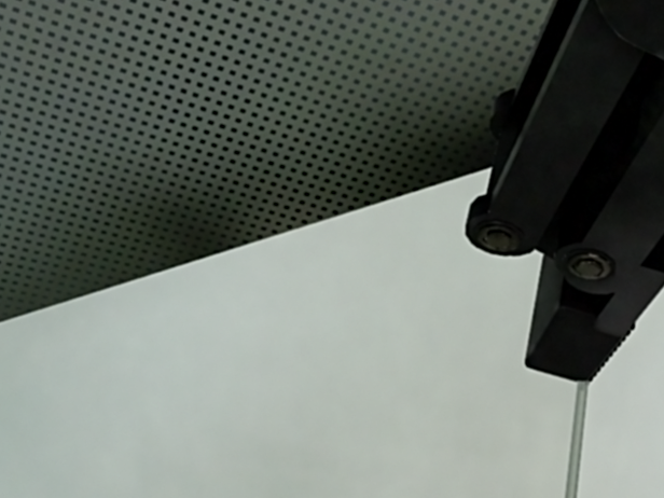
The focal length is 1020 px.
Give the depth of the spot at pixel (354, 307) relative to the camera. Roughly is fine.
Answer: 29 centimetres
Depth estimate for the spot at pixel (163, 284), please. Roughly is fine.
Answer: 32 centimetres
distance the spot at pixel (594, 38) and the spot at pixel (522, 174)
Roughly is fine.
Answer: 2 centimetres
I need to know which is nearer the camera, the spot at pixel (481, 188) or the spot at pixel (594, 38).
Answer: the spot at pixel (594, 38)
